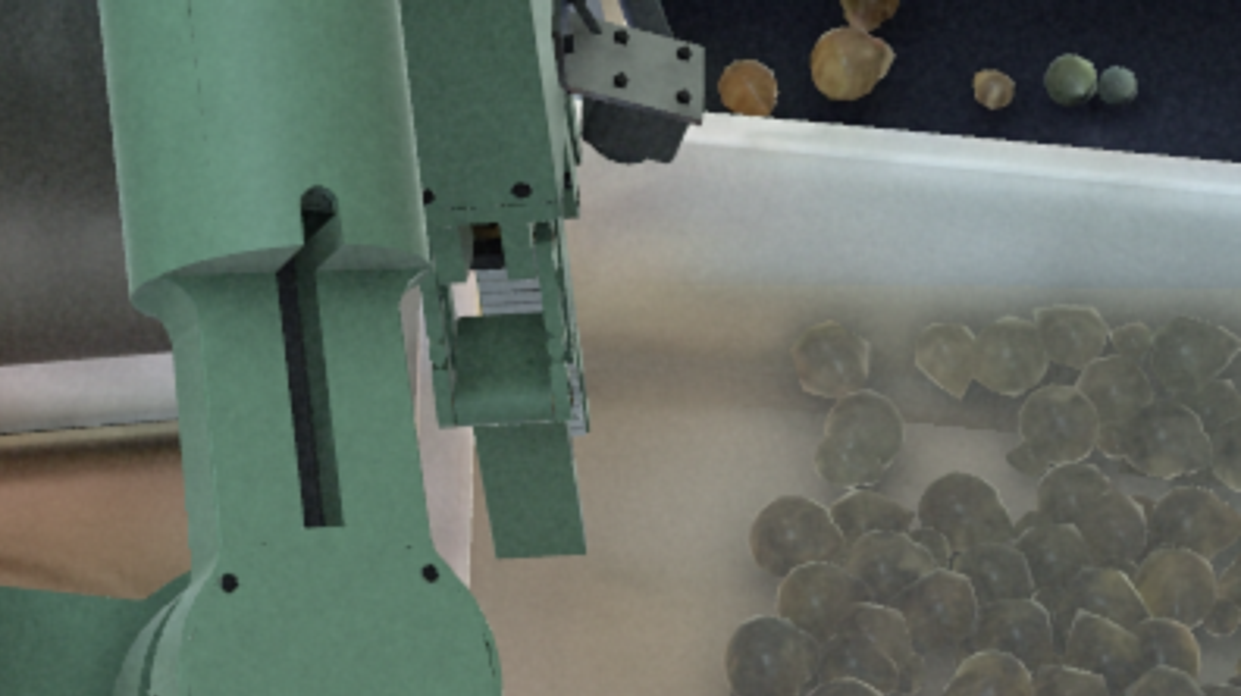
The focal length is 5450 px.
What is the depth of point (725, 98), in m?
1.809
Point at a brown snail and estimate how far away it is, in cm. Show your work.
Position in the image: (860, 64)
Opposite edges: (818, 90), (871, 37)
Size in pixels = sqrt((871 - 818)^2 + (90 - 37)^2) = 75 px
Physical size: about 2.5 cm
Distance = focal length * physical size / size in pixels = 5450 * 2.5 / 75 = 181.7 cm
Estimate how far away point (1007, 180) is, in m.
1.655
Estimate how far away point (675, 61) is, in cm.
131.8
